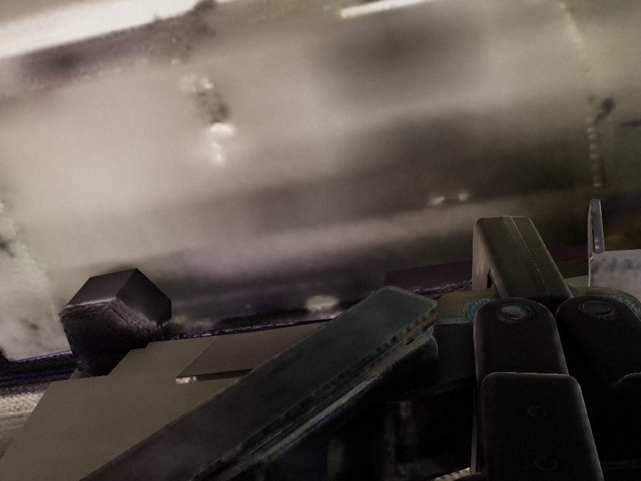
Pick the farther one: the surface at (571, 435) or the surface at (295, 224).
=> the surface at (295, 224)
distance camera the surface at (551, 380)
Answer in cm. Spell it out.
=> ten centimetres
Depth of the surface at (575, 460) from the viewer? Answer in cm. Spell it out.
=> nine centimetres
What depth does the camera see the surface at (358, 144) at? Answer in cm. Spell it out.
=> twenty-eight centimetres
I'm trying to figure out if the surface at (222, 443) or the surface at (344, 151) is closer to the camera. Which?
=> the surface at (222, 443)
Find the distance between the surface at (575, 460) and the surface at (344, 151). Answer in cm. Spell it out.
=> twenty centimetres
